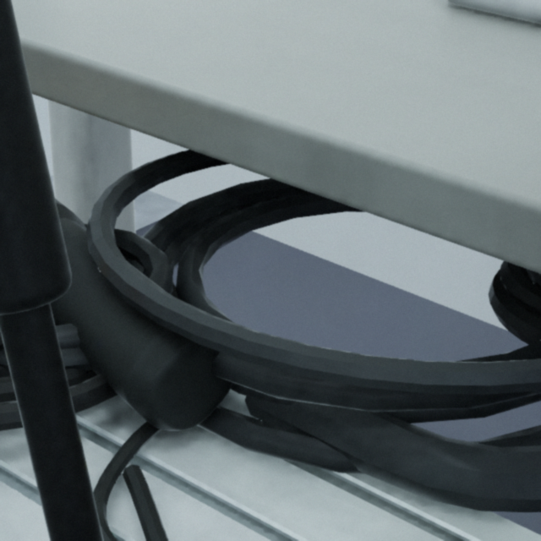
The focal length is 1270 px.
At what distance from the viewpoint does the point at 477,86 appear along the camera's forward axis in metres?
0.412

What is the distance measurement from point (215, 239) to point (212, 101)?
70mm

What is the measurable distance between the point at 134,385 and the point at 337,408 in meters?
0.058

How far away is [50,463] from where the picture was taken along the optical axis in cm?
28.3

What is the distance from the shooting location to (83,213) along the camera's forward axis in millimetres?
925

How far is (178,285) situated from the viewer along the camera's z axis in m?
0.421

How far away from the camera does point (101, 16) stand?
1.568 ft

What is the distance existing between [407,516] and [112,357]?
0.314 ft

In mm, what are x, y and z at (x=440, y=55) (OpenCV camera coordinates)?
(59, -75, 441)

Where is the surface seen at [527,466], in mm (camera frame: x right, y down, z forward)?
(69, 53, 340)

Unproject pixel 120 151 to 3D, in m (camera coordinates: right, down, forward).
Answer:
(-0.110, -0.087, 0.925)

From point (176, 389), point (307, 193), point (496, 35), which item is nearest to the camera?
point (176, 389)

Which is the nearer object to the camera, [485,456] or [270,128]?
[485,456]

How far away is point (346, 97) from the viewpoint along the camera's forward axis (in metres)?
0.401

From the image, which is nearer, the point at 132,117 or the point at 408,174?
the point at 408,174

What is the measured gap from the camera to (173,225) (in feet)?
1.494

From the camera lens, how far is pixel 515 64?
0.432 metres

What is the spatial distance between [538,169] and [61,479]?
158 millimetres

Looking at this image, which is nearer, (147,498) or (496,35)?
(147,498)

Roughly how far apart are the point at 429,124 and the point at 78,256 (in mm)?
117

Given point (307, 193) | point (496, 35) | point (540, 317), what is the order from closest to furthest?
point (540, 317), point (496, 35), point (307, 193)

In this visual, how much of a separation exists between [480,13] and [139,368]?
21.5 centimetres

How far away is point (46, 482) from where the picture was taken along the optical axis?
0.934ft
